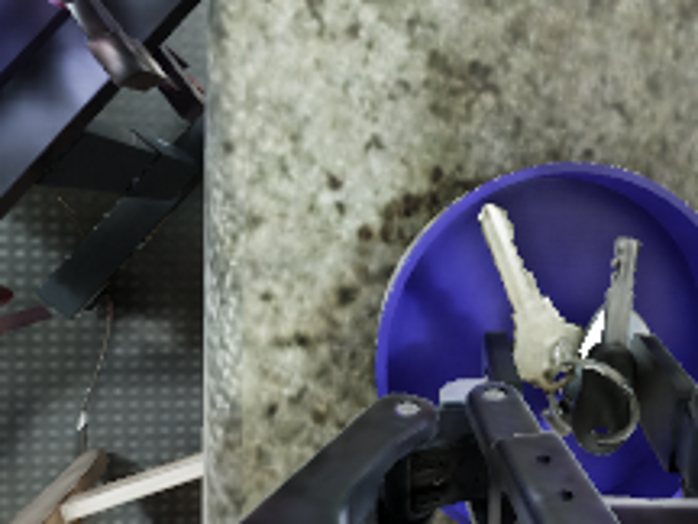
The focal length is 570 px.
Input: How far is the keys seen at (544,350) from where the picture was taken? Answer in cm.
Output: 15.7 centimeters
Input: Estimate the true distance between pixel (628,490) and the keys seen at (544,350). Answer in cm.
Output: 6.5 centimeters
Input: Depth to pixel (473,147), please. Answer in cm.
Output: 17.7 centimeters
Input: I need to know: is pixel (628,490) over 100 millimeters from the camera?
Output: yep
